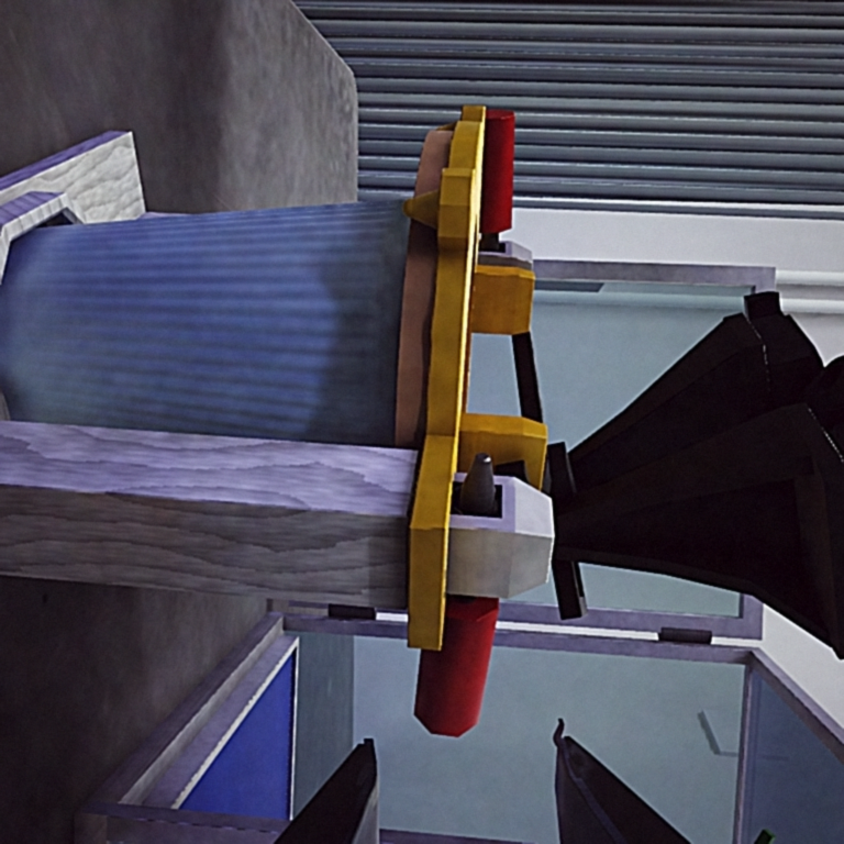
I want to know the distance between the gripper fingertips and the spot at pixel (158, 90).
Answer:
10.7 inches
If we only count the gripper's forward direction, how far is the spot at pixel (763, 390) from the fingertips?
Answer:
3.6 inches
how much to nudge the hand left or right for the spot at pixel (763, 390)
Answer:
3.5 inches to the right
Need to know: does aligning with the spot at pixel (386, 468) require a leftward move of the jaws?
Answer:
yes
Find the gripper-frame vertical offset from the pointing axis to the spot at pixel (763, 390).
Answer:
2.0 inches up
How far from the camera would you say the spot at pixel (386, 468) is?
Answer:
5.3 inches
